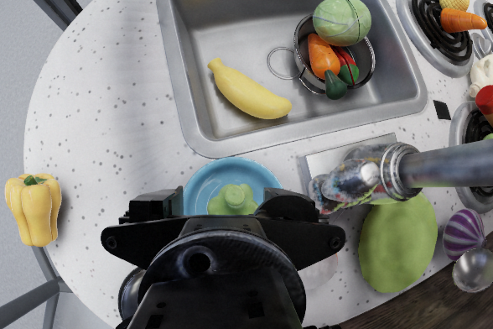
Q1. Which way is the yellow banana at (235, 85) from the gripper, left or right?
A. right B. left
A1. A

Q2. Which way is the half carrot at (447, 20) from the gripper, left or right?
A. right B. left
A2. A

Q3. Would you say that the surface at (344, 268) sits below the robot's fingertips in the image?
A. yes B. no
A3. A

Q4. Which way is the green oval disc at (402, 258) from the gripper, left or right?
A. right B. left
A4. A

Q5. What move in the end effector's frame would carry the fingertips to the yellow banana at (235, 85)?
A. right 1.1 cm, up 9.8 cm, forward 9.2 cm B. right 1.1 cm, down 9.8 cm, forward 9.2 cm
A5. A

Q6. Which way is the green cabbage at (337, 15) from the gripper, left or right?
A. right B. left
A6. A

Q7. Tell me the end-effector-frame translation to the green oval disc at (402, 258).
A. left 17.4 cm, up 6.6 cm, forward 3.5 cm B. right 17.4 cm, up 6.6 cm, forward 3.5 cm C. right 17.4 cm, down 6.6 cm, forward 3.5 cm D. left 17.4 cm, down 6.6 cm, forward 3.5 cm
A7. C

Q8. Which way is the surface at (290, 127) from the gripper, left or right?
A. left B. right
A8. B

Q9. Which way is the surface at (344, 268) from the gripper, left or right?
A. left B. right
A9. B

